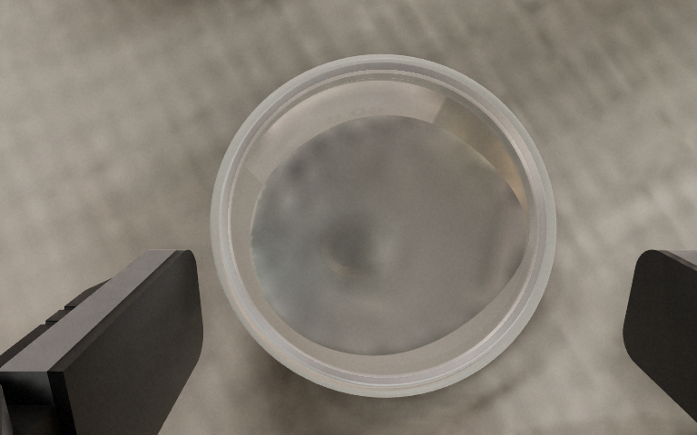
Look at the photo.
[request] Is the spot at x=433, y=10 out past 300 millimetres from the camera?
[reply] no
[request] Please determine whether the spot at x=576, y=21 is closer to the camera than the spot at x=669, y=268.
[reply] no
[request] Give the range difference of the spot at x=212, y=53 relative to the spot at x=69, y=306. I need it in mm.
[reply] 56
[request] Find the distance between the spot at x=42, y=26 and the camera. I need it in mm.
[reply] 121
